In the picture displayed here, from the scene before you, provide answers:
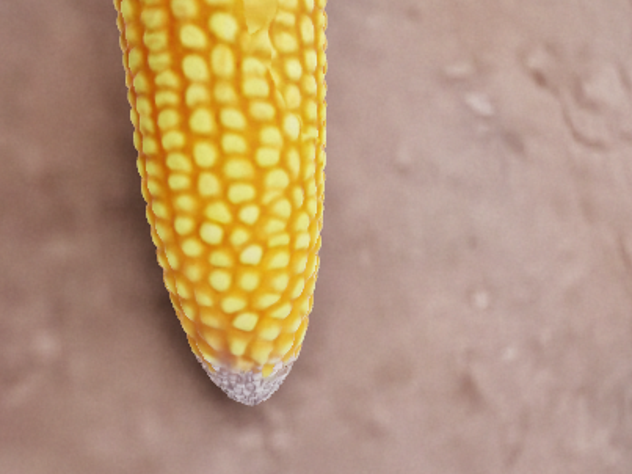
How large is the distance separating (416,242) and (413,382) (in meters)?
0.05

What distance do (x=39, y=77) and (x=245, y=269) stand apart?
88mm

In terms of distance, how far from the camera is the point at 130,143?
0.586ft

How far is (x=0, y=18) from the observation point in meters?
0.17

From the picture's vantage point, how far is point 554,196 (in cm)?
23.1

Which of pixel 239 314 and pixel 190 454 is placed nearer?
pixel 239 314

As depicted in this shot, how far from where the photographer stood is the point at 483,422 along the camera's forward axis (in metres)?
0.21

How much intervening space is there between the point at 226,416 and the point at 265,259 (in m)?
0.06

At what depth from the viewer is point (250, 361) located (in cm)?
14.9

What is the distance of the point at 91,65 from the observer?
180 millimetres

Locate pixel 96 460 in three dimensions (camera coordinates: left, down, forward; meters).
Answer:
(0.060, 0.061, 0.155)

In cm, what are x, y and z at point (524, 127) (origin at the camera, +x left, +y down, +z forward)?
(-8.5, -4.4, 23.5)

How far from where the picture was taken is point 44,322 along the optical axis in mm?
155

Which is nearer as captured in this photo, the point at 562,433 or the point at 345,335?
the point at 345,335

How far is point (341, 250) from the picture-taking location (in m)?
0.20
